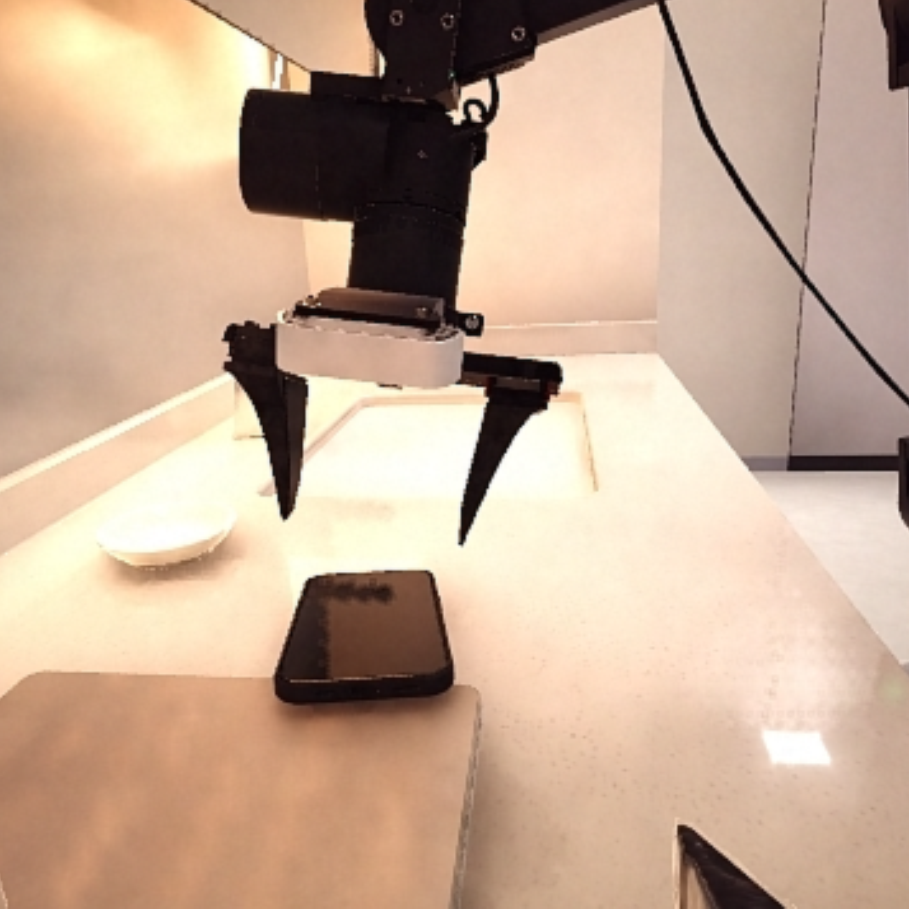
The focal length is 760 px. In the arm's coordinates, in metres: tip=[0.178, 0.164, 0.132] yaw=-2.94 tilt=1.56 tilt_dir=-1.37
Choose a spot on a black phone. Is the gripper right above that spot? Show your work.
Black phone: pixel (350, 658)
Where the gripper would land: below the picture
Gap right in the picture ≈ -0.019 m
Gap up in the picture ≈ 0.236 m
Picture right, in the arm's axes = (cos(yaw), sin(yaw)) = (cos(-2.94), sin(-2.94)) = (-0.980, -0.200)
Picture up, in the arm's axes = (-sin(yaw), cos(yaw)) = (0.200, -0.980)
Move = gap right × picture right + gap up × picture up = -0.019 × (-0.980, -0.200) + 0.236 × (0.200, -0.980) = (0.066, -0.227) m
Goal = tip + move = (0.178, 0.164) + (0.066, -0.227) = (0.244, -0.063) m
Length of the move = √(0.066² + (-0.227)²) = 0.236 m
Lined up (within 0.02 m)? 0.236 ≥ 0.02, so no
